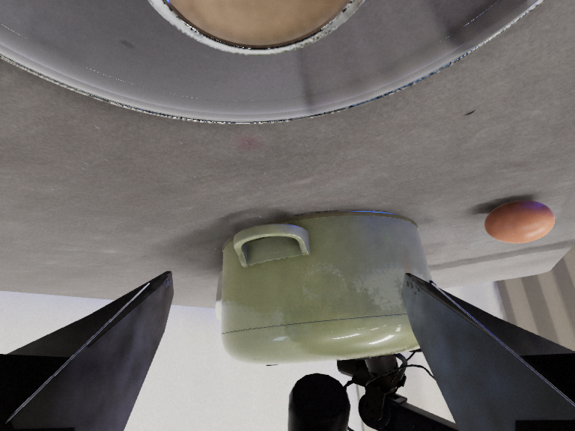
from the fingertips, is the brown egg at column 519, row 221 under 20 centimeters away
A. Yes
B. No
B
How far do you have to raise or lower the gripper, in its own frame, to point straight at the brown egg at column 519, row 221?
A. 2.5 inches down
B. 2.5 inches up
A
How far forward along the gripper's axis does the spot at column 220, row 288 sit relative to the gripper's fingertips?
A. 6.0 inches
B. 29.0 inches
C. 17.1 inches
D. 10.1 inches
D
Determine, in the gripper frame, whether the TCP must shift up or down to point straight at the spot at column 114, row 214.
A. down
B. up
A
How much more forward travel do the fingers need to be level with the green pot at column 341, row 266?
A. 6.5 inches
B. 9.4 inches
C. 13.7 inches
A
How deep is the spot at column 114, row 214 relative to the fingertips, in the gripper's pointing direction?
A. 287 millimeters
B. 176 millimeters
B
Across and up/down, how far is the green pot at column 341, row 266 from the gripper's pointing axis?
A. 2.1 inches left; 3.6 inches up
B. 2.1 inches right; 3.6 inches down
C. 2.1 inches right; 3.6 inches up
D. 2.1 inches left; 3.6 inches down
B
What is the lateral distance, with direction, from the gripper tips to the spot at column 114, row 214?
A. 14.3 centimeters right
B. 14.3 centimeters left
B
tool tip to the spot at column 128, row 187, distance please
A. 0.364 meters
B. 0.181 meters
B
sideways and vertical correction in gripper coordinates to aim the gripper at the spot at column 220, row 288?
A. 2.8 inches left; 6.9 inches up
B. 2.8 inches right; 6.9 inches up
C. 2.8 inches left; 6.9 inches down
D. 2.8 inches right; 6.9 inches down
C
